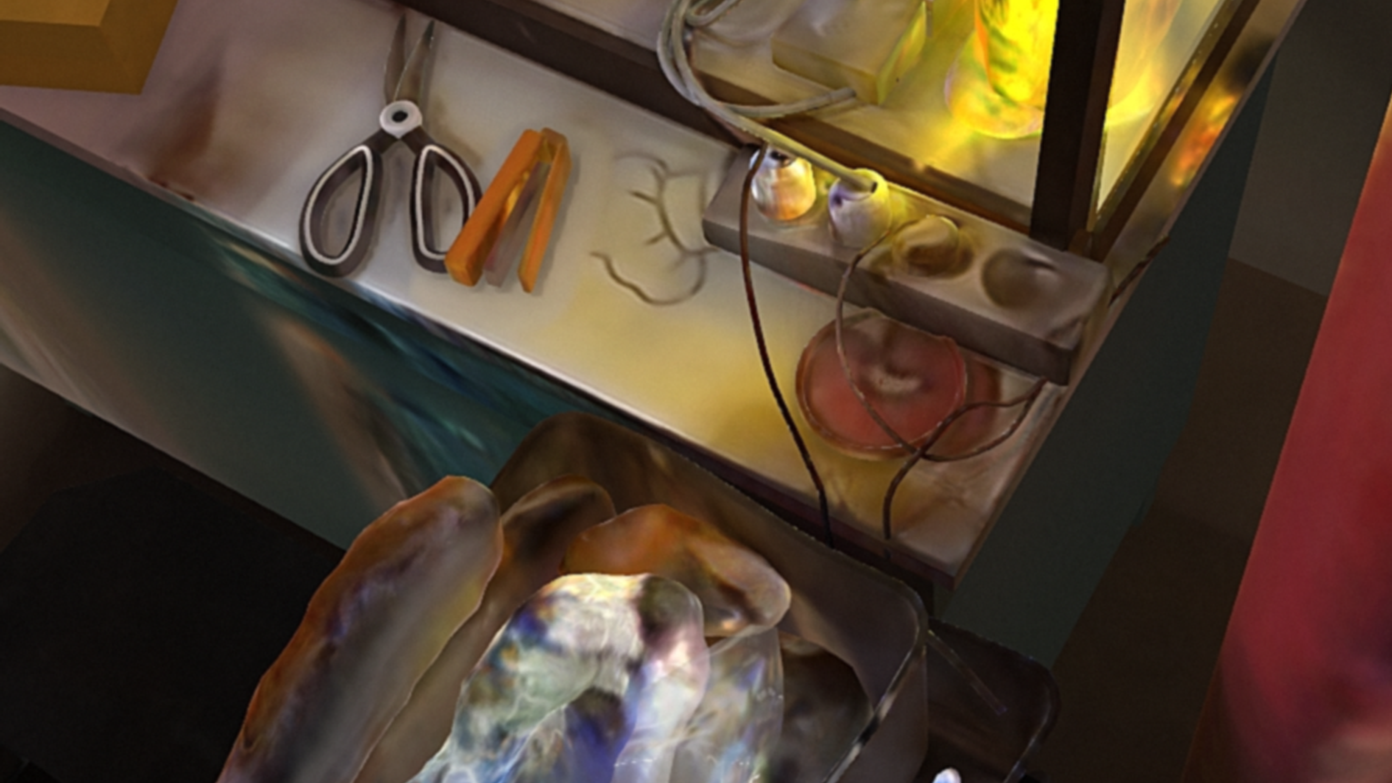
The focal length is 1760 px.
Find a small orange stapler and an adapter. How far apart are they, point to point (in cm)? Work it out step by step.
Small orange stapler: at (509, 223), depth ≈ 94.7 cm
Adapter: at (830, 33), depth ≈ 93.1 cm
Offset across the image ≈ 19.8 cm
Depth offset = 94.7 − 93.1 = 1.6 cm
Total distance = √(offset across the image² + depth offset²) = √(19.8² + 1.6²) = 19.9 cm
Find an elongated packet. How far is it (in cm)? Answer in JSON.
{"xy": [442, 565], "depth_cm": 71.9}
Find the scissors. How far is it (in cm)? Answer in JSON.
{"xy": [363, 156], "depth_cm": 98.7}
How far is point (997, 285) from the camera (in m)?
0.880
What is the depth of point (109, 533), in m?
1.449
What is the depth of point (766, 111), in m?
0.934
